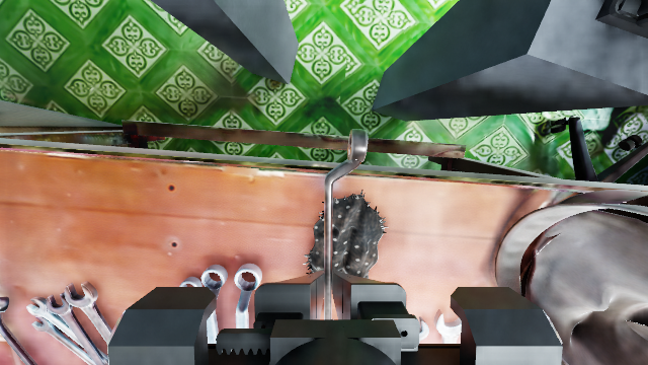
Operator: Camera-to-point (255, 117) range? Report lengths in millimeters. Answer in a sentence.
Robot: From the lens, point (255, 117) is about 906 millimeters away.
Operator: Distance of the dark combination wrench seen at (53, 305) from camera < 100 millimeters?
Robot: No
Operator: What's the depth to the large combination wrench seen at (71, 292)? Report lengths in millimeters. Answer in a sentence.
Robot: Looking through the camera, the large combination wrench seen at (71, 292) is about 248 millimeters away.
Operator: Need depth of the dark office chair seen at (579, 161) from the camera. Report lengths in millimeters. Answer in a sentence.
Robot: The picture puts the dark office chair seen at (579, 161) at a depth of 837 millimeters.
